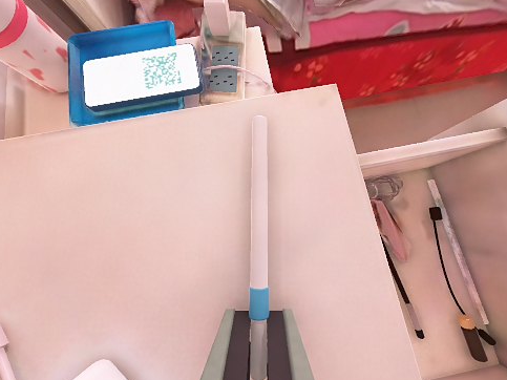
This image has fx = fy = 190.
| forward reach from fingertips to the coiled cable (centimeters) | 18.1 |
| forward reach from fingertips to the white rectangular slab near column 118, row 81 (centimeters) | 19.4 |
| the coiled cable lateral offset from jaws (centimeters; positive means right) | 17.7 |
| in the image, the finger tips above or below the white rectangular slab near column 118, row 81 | below |
